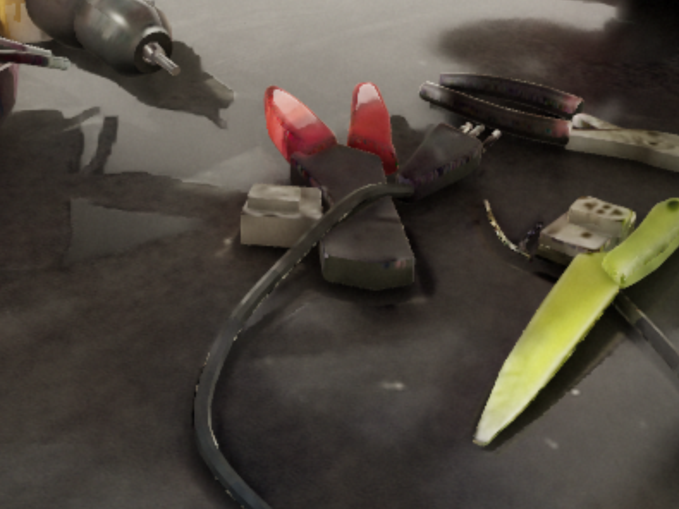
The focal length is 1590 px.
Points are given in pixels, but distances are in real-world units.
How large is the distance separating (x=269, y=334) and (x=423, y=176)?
5.44 inches

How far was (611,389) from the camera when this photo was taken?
659 millimetres

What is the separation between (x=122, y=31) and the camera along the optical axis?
0.837 m

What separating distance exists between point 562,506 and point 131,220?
0.879 ft

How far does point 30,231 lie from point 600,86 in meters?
0.350

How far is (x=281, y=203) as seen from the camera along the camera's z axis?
735 millimetres

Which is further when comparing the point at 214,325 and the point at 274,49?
the point at 274,49

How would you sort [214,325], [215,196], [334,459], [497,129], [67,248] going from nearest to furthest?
[334,459]
[214,325]
[67,248]
[215,196]
[497,129]

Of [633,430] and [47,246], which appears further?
[47,246]

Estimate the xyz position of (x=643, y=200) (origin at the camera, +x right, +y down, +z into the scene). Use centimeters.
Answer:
(15.4, -2.8, 80.2)

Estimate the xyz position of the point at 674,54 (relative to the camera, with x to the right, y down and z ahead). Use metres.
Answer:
(0.204, -0.122, 0.961)

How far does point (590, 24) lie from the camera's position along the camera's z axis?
99.2 centimetres

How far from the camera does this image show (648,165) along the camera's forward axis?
834 millimetres

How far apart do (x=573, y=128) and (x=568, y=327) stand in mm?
195

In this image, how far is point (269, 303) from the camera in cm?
70.2

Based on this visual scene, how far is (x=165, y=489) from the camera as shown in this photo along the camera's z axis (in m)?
0.591

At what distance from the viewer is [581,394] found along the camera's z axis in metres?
0.655
